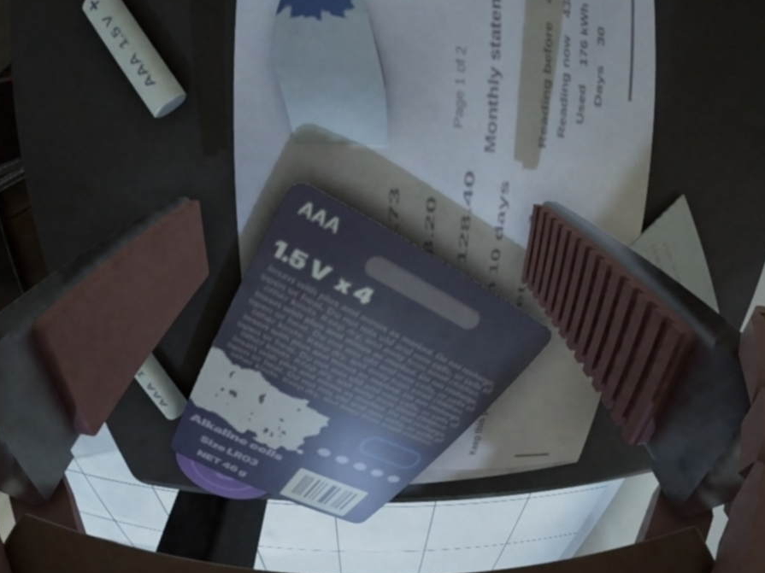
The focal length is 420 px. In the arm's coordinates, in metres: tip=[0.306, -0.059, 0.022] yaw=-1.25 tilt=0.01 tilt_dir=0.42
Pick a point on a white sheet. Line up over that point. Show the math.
White sheet: at (470, 473)
Going straight down, the gripper lands at: (365, 212)
Error right in the image ≈ 0.047 m
Error up in the image ≈ -0.110 m
Image right, in the arm's axes = (cos(yaw), sin(yaw)) = (cos(-1.25), sin(-1.25)) = (0.315, -0.949)
Image up, in the arm's axes = (-sin(yaw), cos(yaw)) = (0.949, 0.315)
Move = error right × image right + error up × image up = 0.047 × (0.315, -0.949) + (-0.110) × (0.949, 0.315) = (-0.090, -0.079) m
Target = tip + move = (0.306, -0.059) + (-0.090, -0.079) = (0.216, -0.138) m
Distance to move = √((-0.090)² + (-0.079)²) = 0.120 m
Lined up already (within 0.02 m)? 0.120 ≥ 0.02, so no
